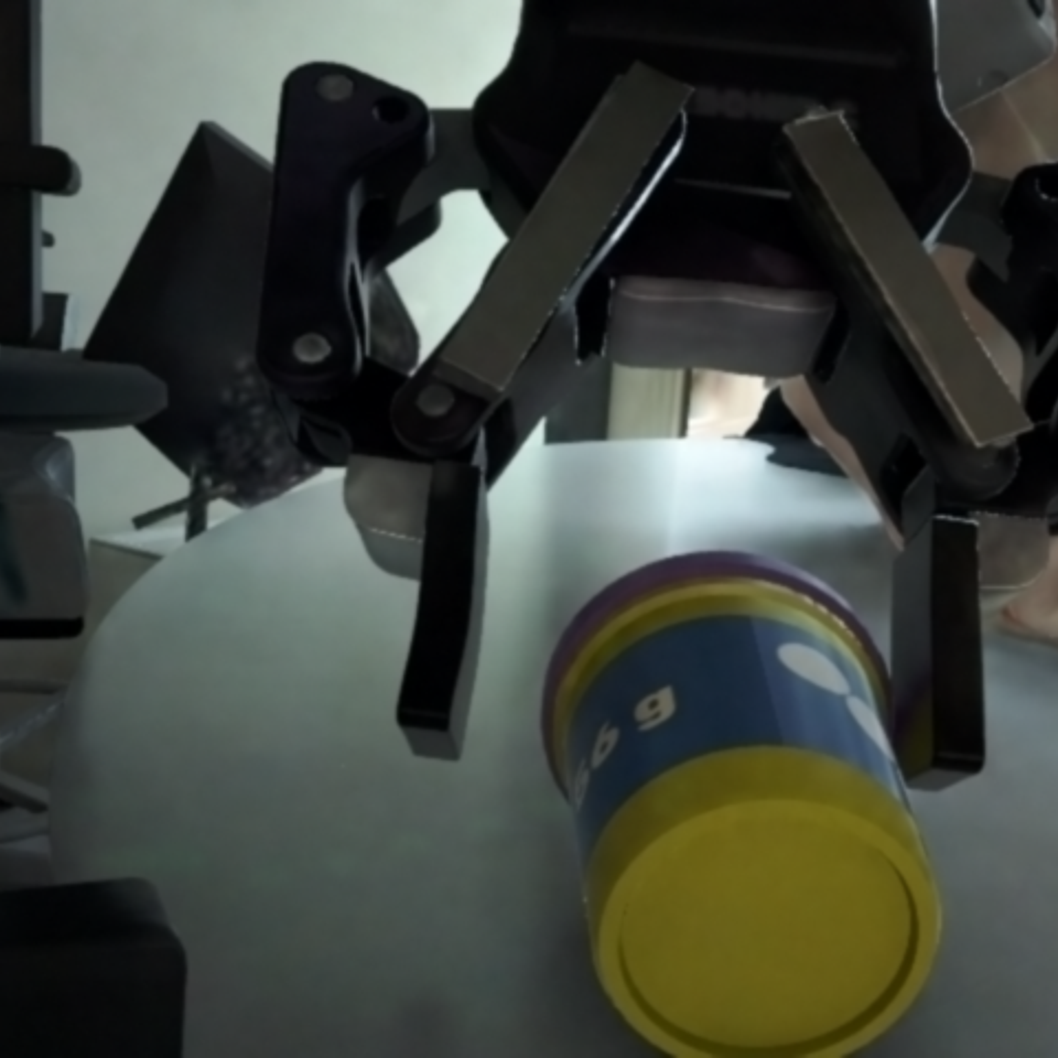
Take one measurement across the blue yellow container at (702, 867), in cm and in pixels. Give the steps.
Real size ~ 3.7 cm
Edge pixels: (578, 853), (907, 791)
Size in the image = sqrt((907 - 578)**2 + (853 - 791)**2) = 335 px
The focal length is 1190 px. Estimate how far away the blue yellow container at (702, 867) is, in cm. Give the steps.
Depth = focal length * real size / size in the image = 1190 * 3.7 / 335 = 13.1 cm
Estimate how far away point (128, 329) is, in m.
1.265
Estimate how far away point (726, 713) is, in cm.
13.2
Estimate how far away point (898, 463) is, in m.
0.193
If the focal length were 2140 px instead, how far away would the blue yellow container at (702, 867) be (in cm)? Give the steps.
Depth = focal length * real size / size in the image = 2140 * 3.7 / 335 = 23.6 cm
